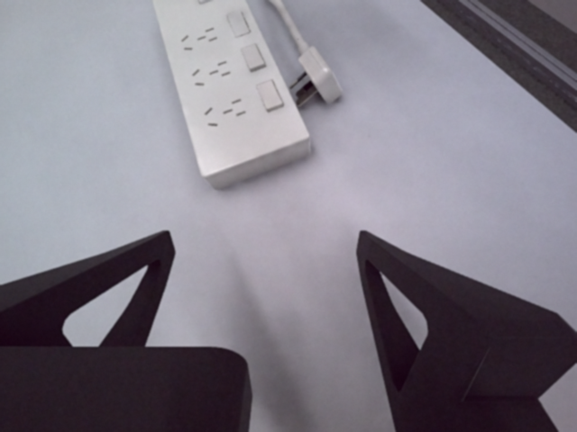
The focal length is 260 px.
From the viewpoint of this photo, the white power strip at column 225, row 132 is 201 millimeters away.
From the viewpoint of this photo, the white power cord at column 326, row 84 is 205 millimeters away.
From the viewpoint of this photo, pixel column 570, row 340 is 48 millimeters away.
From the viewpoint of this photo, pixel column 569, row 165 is 190 millimeters away.
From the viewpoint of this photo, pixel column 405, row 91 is 225 millimeters away.
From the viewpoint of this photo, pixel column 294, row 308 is 179 millimeters away.
